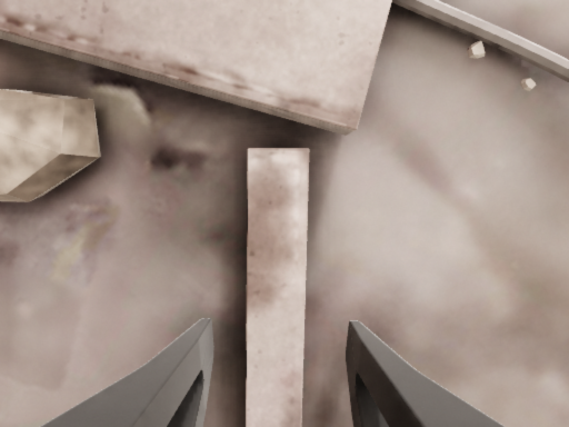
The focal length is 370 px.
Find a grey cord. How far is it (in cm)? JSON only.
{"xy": [530, 56], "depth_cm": 10.4}
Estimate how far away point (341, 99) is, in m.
0.089
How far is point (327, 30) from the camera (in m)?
0.088
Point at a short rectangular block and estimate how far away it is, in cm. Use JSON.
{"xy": [285, 260], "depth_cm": 10.0}
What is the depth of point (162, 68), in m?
0.089
